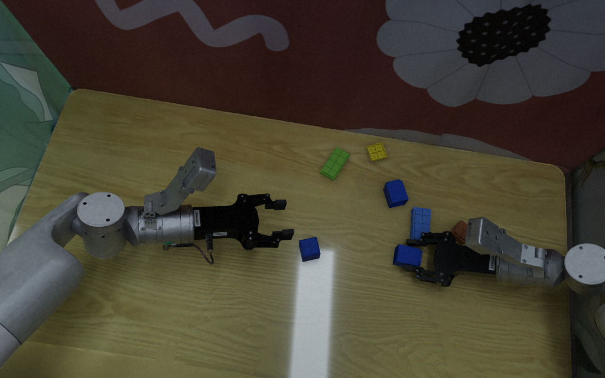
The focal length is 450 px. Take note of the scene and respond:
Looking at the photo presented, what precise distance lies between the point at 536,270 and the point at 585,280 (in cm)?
6.1

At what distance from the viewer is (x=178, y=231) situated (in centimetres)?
63.2

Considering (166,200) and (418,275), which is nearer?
(166,200)

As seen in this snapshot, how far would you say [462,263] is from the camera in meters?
0.729

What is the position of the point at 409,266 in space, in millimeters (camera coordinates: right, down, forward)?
(184, 134, 772)

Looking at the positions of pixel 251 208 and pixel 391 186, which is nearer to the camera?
pixel 251 208

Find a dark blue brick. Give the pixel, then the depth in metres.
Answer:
(400, 194), 0.822 metres

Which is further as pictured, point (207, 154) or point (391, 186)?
point (391, 186)

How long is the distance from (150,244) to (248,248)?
140 millimetres

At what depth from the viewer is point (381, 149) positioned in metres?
0.881

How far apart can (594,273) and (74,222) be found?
0.710 m

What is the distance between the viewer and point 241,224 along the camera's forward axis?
26.38 inches

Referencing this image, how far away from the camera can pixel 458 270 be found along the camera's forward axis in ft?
2.387

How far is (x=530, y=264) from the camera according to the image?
2.094 ft

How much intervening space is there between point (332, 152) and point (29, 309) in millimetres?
561

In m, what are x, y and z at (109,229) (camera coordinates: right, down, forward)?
(-0.253, 0.053, 0.589)

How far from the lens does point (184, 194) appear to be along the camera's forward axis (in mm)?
585

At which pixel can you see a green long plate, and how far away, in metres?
[340, 161], 0.864 metres

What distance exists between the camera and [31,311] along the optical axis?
51.6cm
